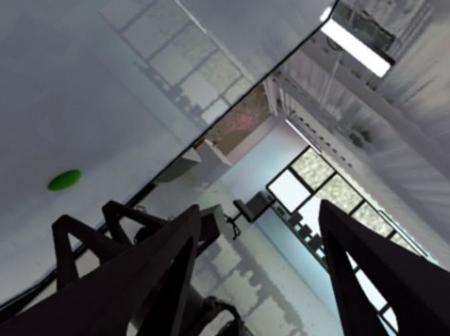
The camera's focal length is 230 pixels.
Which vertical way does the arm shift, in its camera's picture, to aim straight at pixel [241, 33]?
up
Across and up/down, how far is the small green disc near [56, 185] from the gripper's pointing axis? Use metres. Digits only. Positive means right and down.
(-0.205, 0.057)
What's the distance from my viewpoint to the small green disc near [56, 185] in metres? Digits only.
0.230
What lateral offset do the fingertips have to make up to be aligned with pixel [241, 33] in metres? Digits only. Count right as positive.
-0.021
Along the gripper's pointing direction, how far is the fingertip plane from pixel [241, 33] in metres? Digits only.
0.221
